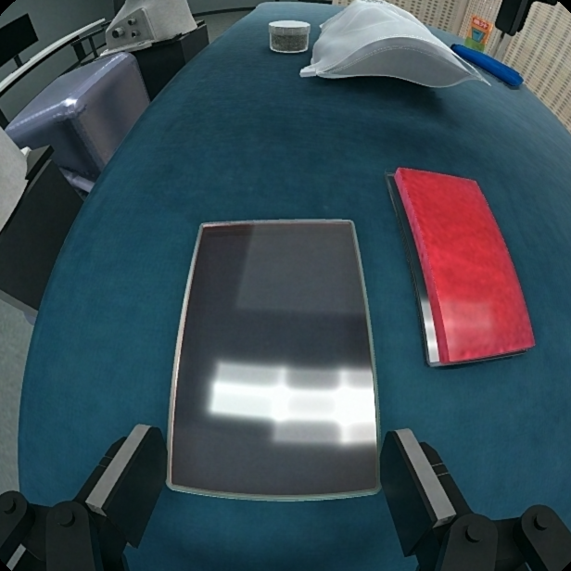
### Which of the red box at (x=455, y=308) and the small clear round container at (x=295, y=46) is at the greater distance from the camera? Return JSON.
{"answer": "small clear round container"}

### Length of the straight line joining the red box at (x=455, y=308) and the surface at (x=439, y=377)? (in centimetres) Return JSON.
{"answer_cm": 3}

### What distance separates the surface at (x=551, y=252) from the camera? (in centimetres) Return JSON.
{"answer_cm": 14}

